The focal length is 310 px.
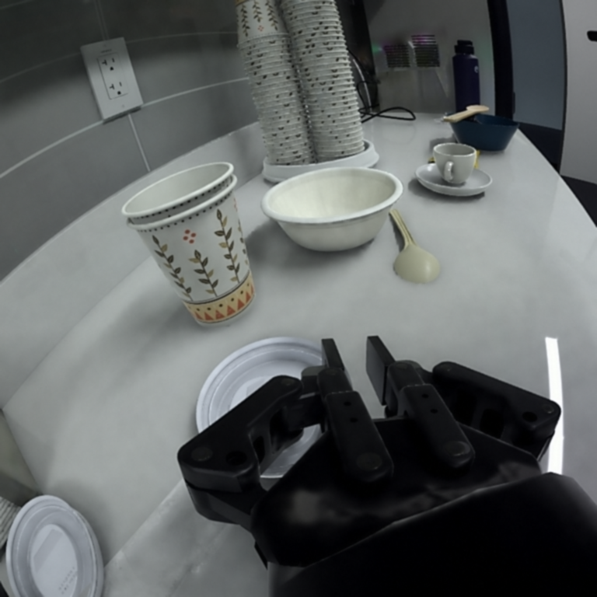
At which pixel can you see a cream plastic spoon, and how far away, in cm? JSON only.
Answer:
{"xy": [410, 258], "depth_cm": 26.6}

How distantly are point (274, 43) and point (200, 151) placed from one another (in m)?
0.218

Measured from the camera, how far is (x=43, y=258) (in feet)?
0.854

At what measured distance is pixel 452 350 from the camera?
0.637 feet

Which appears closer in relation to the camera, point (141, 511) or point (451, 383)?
point (451, 383)

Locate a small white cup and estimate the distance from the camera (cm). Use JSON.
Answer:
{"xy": [452, 159], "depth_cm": 34.7}

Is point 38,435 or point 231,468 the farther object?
point 38,435

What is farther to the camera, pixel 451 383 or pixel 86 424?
pixel 86 424

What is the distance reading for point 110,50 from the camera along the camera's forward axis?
0.258 m

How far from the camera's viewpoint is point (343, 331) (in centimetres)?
22.9

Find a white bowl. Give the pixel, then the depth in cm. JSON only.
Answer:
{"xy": [323, 204], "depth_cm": 38.2}

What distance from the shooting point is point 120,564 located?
0.111m

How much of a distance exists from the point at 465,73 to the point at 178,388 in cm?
110.4

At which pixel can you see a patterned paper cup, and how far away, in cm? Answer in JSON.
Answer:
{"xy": [182, 241], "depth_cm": 19.3}

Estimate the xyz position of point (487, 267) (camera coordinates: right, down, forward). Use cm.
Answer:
(17.9, -3.0, 25.1)

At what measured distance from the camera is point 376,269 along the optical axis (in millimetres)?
279

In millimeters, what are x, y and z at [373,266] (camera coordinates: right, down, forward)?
(71, -31, 284)

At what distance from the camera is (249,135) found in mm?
536

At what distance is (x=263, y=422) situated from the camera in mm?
96

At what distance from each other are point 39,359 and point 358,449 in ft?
1.241

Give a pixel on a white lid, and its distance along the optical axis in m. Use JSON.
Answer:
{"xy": [52, 527], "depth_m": 0.121}

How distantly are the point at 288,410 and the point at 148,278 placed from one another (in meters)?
0.311
